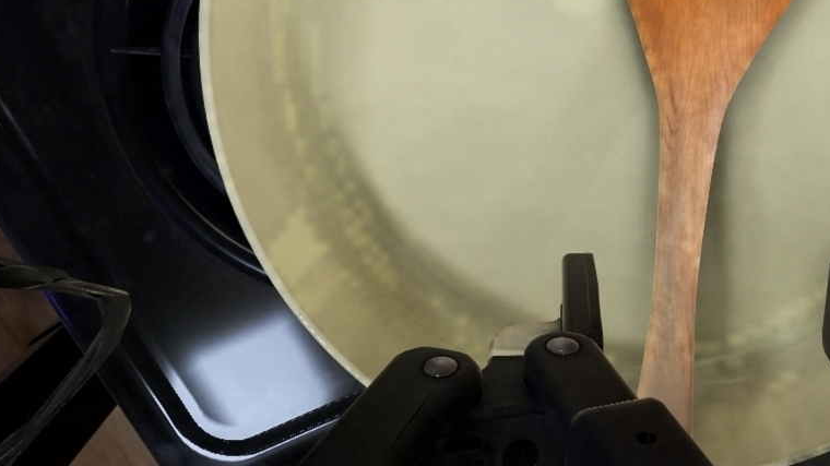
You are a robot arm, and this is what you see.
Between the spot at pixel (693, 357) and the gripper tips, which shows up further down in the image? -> The spot at pixel (693, 357).
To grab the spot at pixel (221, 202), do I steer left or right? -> Left.
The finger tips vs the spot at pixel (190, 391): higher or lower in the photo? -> Higher.
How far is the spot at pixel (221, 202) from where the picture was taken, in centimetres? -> 32.5 centimetres.
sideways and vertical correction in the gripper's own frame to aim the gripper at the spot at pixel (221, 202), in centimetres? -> Left: 16.8 centimetres; down: 3.4 centimetres.
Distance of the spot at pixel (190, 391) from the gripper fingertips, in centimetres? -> 25.7 centimetres.
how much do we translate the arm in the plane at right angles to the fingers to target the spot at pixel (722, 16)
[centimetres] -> Right: 2.5 centimetres; up: 4.5 centimetres.
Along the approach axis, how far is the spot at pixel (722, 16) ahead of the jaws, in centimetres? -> 12.1 centimetres.
